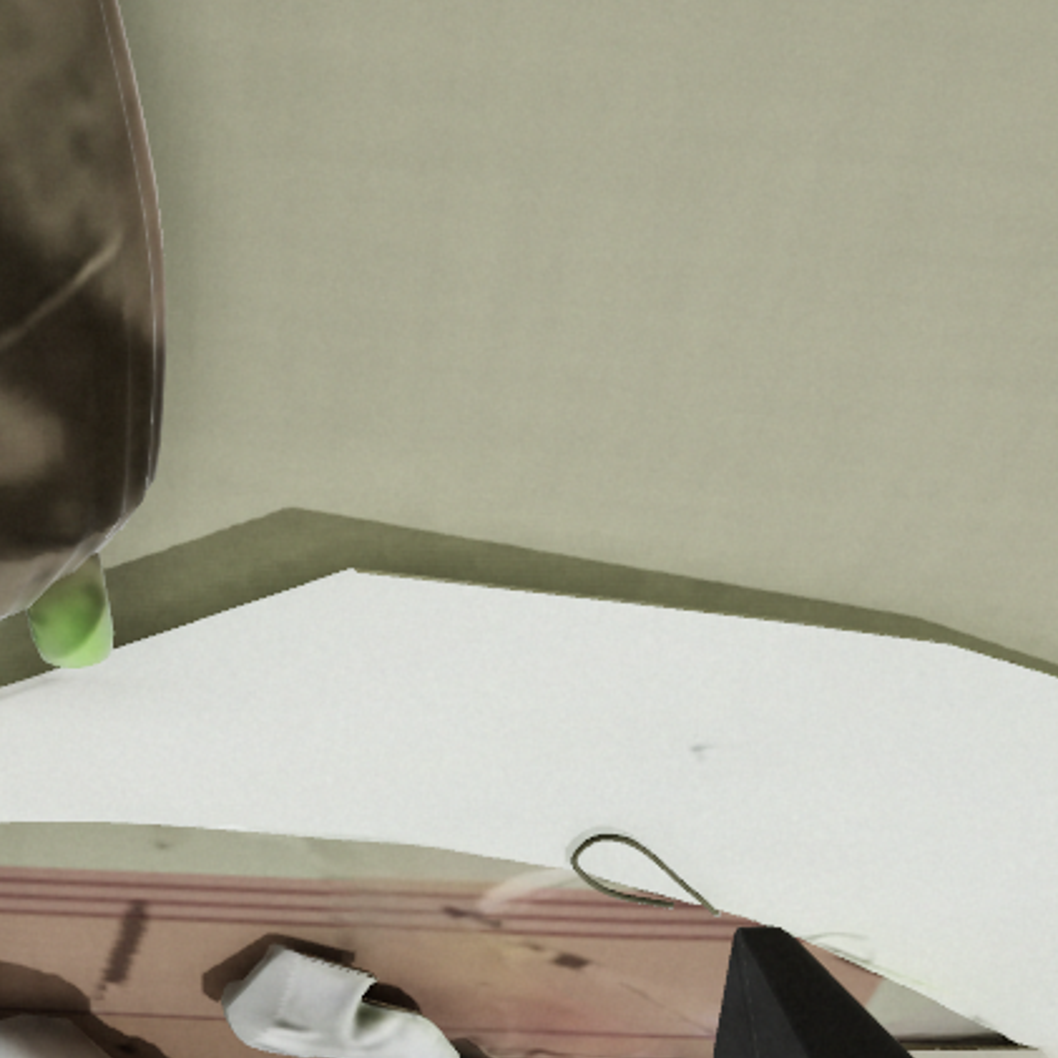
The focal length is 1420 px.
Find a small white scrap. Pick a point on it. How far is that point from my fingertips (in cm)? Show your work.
Where the fingertips would meet: pixel (306, 1014), depth ≈ 9.3 cm
Small white scrap: pixel (285, 993), depth ≈ 22.5 cm
Forward = object depth - fingertip depth = 22.5 - 9.3 = 13.2 cm
Right of the fingertips ≈ -1.1 cm
Down from the fingertips ≈ 4.2 cm
Total distance = √(forward² + right² + down²) = √(13.2² + (-1.1)² + 4.2²) = 13.9 cm
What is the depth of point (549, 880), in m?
0.208
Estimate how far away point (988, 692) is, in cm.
16.5
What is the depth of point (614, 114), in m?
0.116
